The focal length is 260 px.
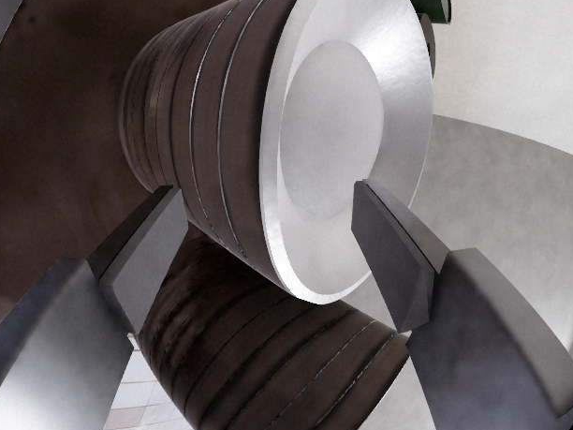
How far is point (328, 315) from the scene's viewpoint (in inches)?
8.61

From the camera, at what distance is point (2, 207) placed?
15.4cm

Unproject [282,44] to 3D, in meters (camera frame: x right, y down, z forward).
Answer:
(0.000, -0.056, 0.074)

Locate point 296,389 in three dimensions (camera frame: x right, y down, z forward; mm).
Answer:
(9, 123, 157)

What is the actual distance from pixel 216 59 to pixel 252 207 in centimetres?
6.6

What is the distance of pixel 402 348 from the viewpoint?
18.6 centimetres

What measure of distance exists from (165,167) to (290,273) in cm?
10.2

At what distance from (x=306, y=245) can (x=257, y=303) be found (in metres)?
0.091

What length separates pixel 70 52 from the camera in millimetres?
162

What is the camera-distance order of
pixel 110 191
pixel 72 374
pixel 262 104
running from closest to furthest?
1. pixel 72 374
2. pixel 262 104
3. pixel 110 191

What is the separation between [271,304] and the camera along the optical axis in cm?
22.3

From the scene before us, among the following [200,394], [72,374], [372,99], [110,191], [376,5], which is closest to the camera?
[72,374]

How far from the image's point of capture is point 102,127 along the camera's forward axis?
22.1 centimetres

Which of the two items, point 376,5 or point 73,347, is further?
point 376,5

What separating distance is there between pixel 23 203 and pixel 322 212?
0.302m

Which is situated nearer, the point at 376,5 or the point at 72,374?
the point at 72,374

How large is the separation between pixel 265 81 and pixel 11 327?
0.288ft

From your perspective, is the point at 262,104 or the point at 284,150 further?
the point at 284,150

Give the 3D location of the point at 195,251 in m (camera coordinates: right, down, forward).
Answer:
(-0.105, 0.043, 0.290)

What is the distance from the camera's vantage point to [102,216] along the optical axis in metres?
0.253

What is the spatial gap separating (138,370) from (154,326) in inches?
62.50

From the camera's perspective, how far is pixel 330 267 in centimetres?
18.6

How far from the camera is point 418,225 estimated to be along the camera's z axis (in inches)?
2.02
